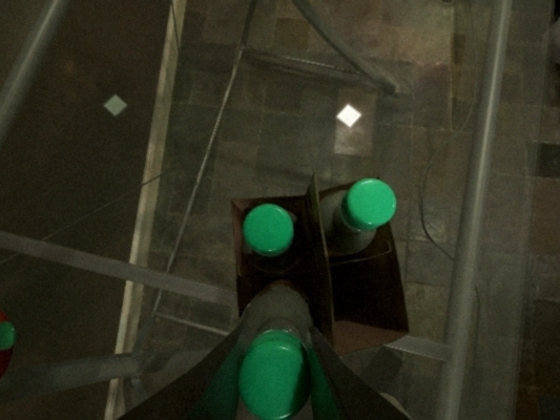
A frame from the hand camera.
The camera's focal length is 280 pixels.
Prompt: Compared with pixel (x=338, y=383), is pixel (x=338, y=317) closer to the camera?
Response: no

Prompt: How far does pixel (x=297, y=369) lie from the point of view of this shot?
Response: 0.093 m

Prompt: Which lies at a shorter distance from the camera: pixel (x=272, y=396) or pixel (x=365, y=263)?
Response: pixel (x=272, y=396)

